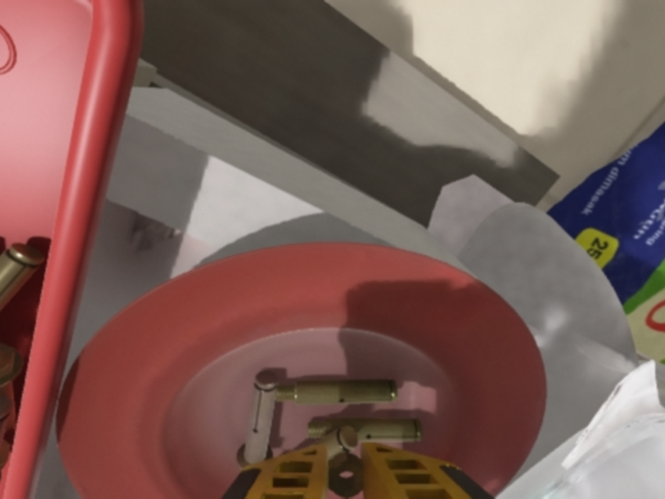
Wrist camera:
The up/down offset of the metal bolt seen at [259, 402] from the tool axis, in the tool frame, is 5 mm up.
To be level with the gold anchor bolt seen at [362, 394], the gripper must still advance 38 mm.
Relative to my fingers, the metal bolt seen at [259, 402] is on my left.
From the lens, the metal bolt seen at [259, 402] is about 163 mm away.
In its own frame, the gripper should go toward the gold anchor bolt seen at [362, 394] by 10 mm to the right and 6 mm up.
